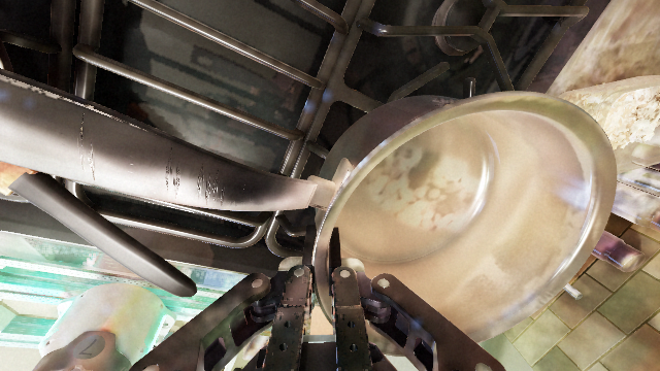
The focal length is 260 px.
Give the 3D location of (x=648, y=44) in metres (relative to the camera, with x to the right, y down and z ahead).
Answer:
(0.439, -0.194, 0.362)

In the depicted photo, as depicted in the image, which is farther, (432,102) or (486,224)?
(486,224)

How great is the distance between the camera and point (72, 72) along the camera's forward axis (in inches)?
10.25

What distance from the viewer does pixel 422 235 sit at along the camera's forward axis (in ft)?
0.846

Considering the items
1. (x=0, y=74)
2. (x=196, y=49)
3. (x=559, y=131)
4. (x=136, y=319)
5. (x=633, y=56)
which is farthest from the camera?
(x=136, y=319)

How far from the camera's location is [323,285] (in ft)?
0.484

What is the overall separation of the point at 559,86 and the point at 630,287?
36.3 centimetres

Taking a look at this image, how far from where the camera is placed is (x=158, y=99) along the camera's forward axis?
0.285m

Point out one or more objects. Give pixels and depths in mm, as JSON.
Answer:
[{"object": "stove grate", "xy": [484, 38], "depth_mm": 252}, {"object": "saucepan", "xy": [495, 257], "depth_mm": 220}]

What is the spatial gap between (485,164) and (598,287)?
0.466 m

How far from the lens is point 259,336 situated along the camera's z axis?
618 mm

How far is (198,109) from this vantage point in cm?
29.7

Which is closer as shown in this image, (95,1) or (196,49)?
(95,1)

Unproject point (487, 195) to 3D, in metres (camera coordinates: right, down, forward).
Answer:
(0.144, 0.009, 0.239)

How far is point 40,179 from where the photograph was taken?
0.666 feet

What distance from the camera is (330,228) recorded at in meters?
0.132

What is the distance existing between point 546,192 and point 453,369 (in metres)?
0.156

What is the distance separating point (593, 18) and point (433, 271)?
37.1 cm
